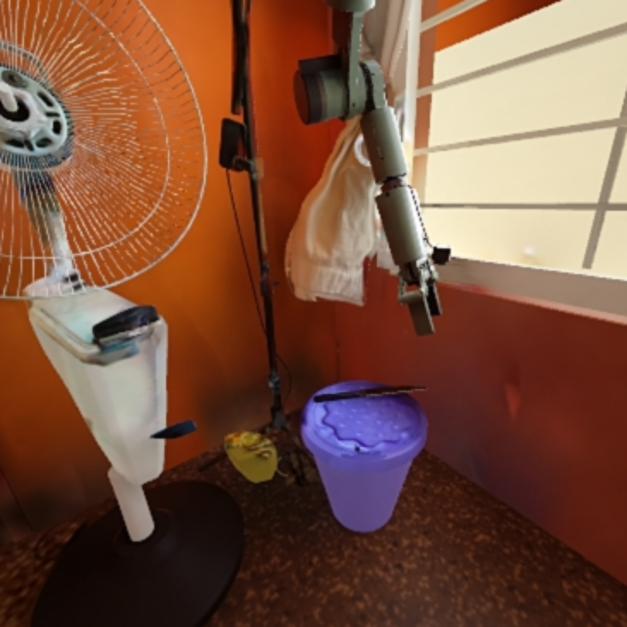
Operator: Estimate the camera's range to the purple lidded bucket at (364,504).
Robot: Approx. 532 millimeters
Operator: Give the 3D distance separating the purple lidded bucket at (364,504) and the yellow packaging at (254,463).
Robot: Approx. 237 millimeters
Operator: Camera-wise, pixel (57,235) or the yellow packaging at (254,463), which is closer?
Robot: Pixel (57,235)
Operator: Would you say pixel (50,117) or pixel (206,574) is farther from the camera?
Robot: Pixel (206,574)
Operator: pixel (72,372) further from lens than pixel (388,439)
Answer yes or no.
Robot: No
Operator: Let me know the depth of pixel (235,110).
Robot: Approx. 506 millimeters
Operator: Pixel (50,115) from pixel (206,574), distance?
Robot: Approx. 666 millimeters
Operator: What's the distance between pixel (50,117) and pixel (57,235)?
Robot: Approx. 130 millimeters
